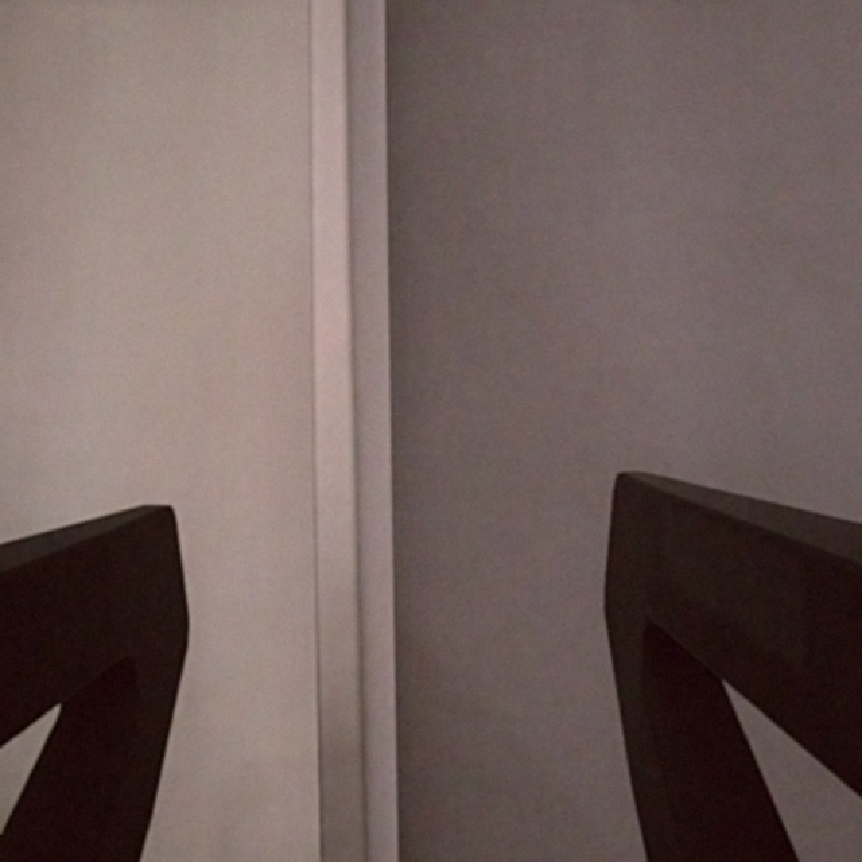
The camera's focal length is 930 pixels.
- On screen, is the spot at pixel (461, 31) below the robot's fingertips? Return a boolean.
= false
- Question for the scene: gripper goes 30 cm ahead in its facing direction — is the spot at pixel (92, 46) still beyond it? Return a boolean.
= false
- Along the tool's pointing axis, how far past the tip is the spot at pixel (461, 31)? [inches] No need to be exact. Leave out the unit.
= 4
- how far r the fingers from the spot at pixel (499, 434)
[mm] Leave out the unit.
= 73
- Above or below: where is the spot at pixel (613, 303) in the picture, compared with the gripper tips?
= above
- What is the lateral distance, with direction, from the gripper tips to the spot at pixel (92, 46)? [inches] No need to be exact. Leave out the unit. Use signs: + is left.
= 2
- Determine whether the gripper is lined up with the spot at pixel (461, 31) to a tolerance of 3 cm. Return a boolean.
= false
